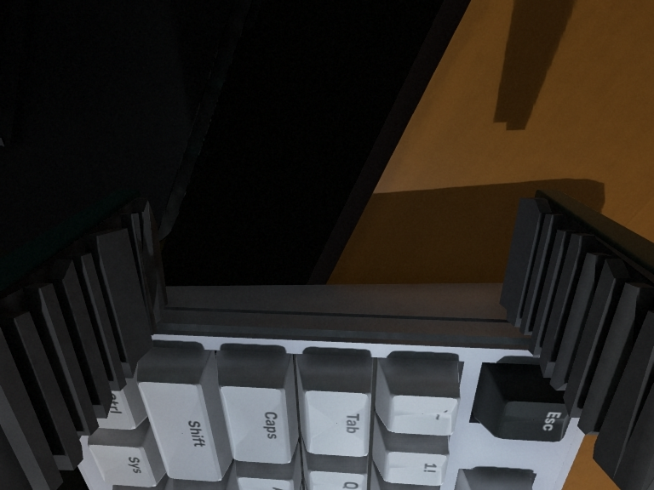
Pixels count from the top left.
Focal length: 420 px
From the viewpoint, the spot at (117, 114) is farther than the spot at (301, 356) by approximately 35.4 centimetres.
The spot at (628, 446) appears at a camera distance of 4.8 centimetres.
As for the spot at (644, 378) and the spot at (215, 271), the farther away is the spot at (215, 271).
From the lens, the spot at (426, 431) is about 9.8 centimetres away.
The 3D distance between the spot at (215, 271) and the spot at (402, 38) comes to 64.3 centimetres.
